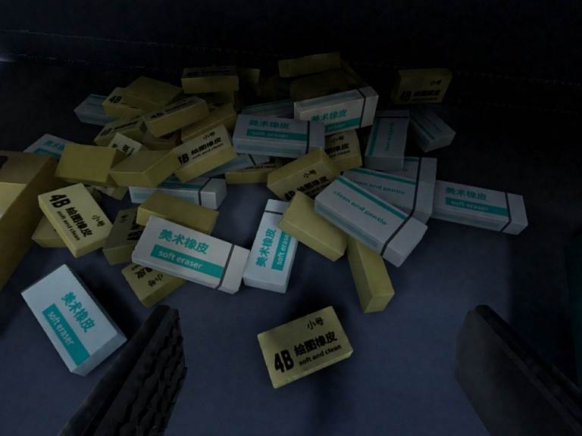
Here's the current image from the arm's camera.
> I want the one farther from the camera, the surface at (409, 250) or the surface at (424, 245).
the surface at (424, 245)
> Which would the camera see as farther away: the surface at (459, 156) or the white eraser near (214, 263)?
I think the surface at (459, 156).
> Who's closer to the camera, the surface at (499, 139) or the surface at (385, 238)?
Pretty sure it's the surface at (385, 238).
> What's the spatial distance between the surface at (385, 238) and the white eraser near (214, 263)? (Unit: inches)
I'd say 3.2 in.
